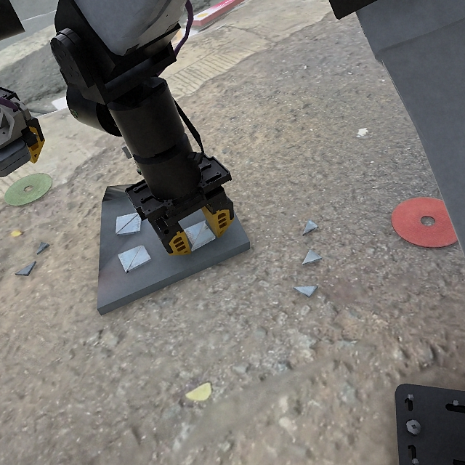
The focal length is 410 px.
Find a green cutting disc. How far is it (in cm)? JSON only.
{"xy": [43, 186], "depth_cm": 67.1}
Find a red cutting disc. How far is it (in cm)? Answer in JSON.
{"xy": [437, 235], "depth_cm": 46.2}
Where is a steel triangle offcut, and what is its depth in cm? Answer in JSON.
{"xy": [199, 242], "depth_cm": 49.8}
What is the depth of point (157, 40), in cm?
30.6
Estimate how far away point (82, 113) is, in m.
0.40
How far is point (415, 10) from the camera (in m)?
0.13
